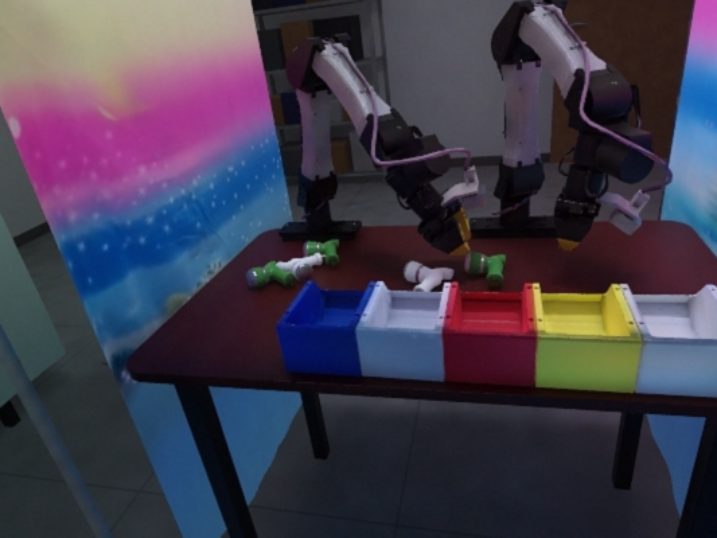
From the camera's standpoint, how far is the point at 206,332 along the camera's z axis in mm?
883

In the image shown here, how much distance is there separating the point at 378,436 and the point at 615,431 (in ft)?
2.396

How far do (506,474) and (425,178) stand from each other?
99.9 centimetres

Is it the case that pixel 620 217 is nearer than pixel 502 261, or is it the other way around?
pixel 620 217

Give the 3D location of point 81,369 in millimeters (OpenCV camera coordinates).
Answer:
(-1205, 436, 2167)

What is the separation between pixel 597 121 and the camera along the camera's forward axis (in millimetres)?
762

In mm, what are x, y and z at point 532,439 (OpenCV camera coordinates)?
(535, 525, 1511)

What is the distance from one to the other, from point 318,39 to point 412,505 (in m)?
1.186

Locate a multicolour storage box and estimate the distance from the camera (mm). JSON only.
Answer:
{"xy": [475, 342], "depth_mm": 645}

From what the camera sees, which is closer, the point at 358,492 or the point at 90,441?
the point at 358,492

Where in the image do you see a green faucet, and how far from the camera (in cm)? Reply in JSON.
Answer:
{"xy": [484, 262], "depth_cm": 93.1}

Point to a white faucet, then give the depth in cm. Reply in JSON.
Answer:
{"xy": [303, 269], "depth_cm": 99.7}

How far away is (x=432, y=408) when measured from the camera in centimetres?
168.5

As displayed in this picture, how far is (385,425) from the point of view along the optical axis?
5.379 feet

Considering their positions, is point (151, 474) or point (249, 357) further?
point (151, 474)

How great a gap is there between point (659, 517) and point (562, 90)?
111.1 centimetres

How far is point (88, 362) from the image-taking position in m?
2.208

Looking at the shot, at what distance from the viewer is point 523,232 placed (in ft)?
3.491

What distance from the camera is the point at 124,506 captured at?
58.33 inches

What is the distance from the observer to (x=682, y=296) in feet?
2.338
